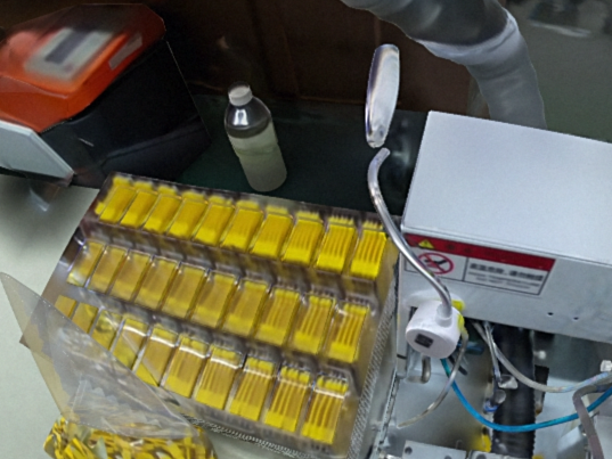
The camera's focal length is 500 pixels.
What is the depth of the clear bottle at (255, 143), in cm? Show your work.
True size: about 6.2 cm
Edge pixels: (234, 149), (276, 138)
Size in pixels = sqrt((276 - 234)^2 + (149 - 138)^2) = 43 px
Depth = focal length * true size / size in pixels = 500 * 6.2 / 43 = 72.1 cm
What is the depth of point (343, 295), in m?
0.493
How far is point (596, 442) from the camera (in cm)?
18.3
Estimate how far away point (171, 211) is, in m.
0.571
